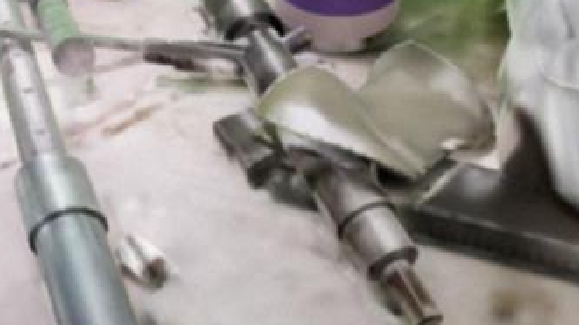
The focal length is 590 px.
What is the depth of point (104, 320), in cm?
18.0
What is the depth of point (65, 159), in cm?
22.6
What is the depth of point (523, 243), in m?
0.215
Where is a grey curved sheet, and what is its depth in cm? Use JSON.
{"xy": [410, 137], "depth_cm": 23.6}
